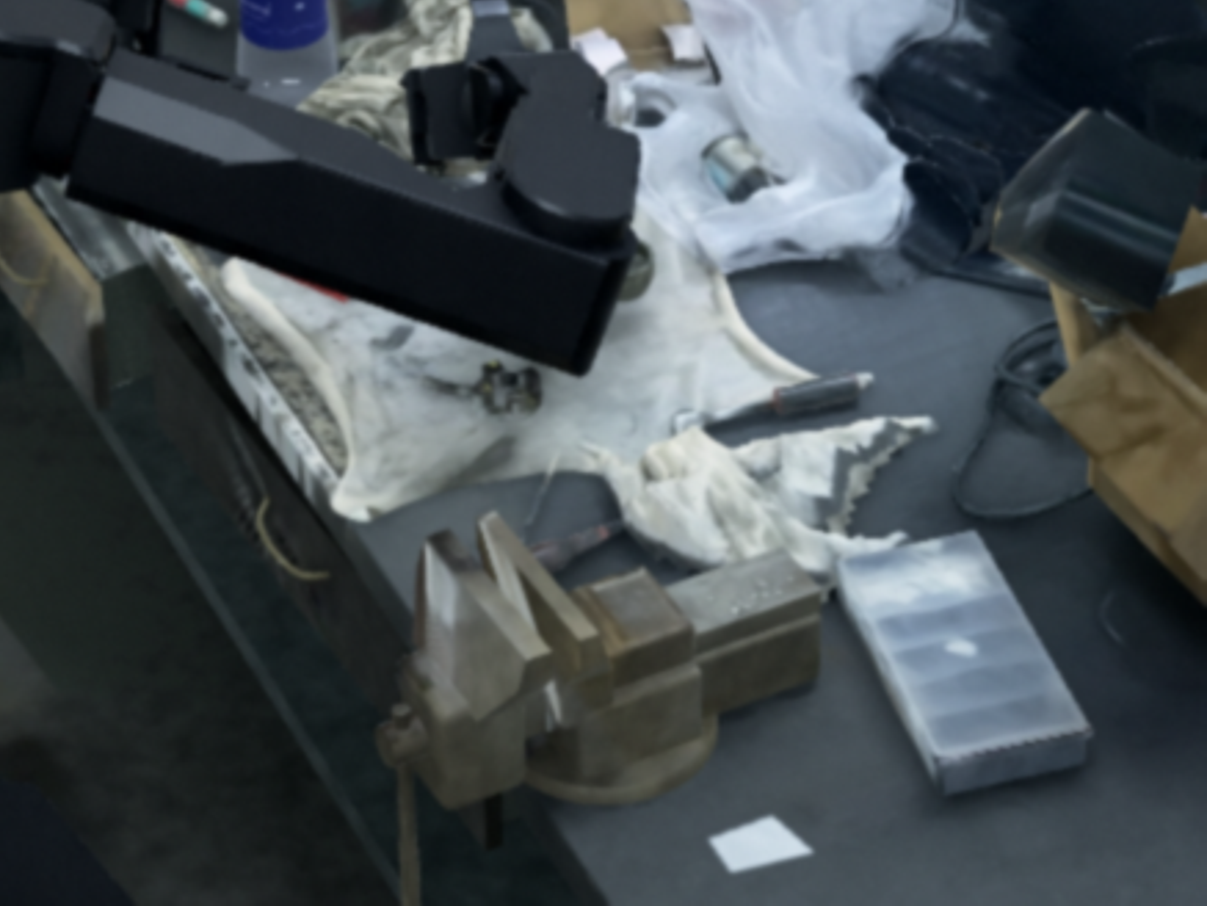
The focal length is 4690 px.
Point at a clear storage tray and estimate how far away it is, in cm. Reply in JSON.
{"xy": [957, 620], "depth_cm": 318.3}
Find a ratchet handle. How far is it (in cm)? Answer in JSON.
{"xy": [807, 393], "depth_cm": 339.7}
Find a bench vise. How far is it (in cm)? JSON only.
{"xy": [633, 733], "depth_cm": 309.4}
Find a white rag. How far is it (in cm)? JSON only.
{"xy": [711, 512], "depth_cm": 328.6}
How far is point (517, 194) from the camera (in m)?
2.802
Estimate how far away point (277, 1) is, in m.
3.607
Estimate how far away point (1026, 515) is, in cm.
329.8
